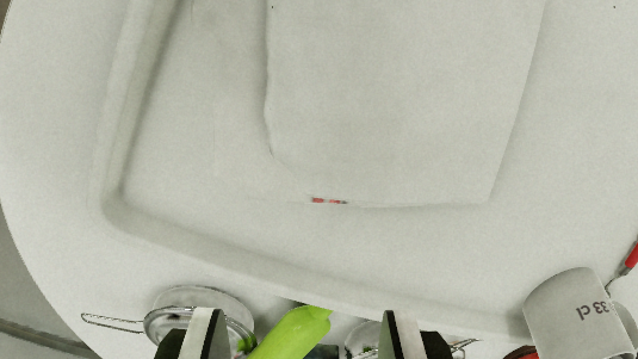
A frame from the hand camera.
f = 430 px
### distance from fingertips to the white mug at (568, 322) (cm)?
30.2 centimeters

### How close are the fingertips to the white towel at (352, 122), distance-wise (cm)?
14.1 centimeters

### how far is the bright green bottle at (298, 334) off the gripper centerline, left or right (cm)?
left by 0.9 centimeters

### Identify the one nearer the gripper fingertips: point (332, 315) or point (515, 128).
point (515, 128)

### For alignment with point (254, 200), is a left correction of the hand required? True or false?
true

### camera view, up or down, to get the fingers pointed at the bright green bottle at (298, 334)
down

### After a 20 centimeters push forward along its pointing axis, is the end effector still shy of the bright green bottle at (298, 334)? True or false?
false

